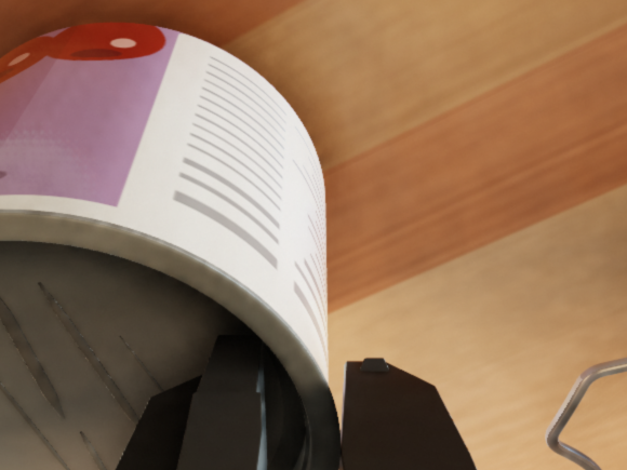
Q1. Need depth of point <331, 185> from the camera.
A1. approximately 0.160m

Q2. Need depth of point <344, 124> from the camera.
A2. approximately 0.153m

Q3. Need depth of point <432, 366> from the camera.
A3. approximately 0.186m

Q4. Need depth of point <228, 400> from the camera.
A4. approximately 0.088m

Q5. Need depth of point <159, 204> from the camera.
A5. approximately 0.090m

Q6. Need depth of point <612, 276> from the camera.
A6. approximately 0.172m

